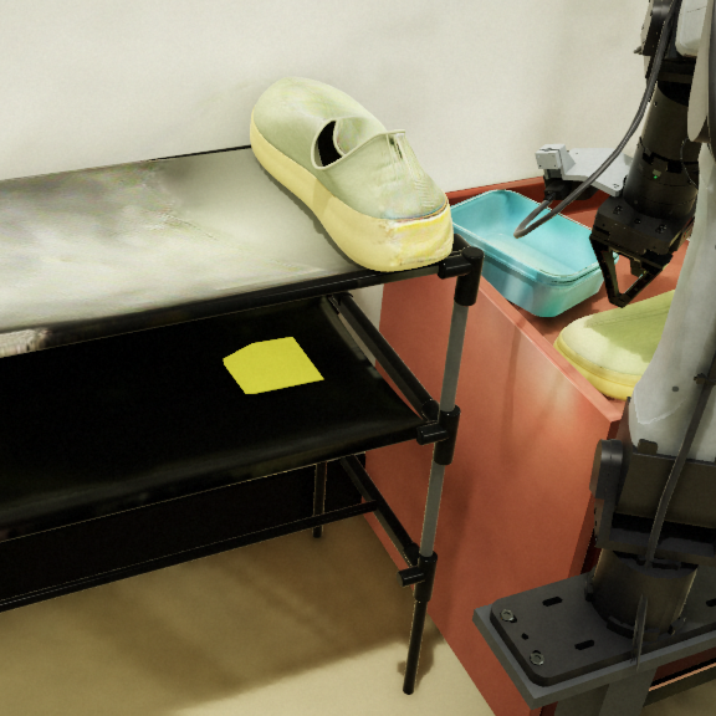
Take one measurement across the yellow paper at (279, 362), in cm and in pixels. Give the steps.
Actual size ≈ 7.9 cm
Opposite edges: (231, 373), (308, 357)
Apparent size = √((308 − 231)² + (373 − 357)²) = 79 px
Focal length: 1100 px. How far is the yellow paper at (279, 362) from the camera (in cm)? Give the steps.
Distance = focal length × actual size ÷ apparent size = 1100 × 7.9 ÷ 79 = 110.0 cm
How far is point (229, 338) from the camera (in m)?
1.097
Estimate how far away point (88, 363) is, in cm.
105.1
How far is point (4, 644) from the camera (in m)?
1.254
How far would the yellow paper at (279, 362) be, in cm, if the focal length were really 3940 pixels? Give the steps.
Distance = focal length × actual size ÷ apparent size = 3940 × 7.9 ÷ 79 = 394.0 cm
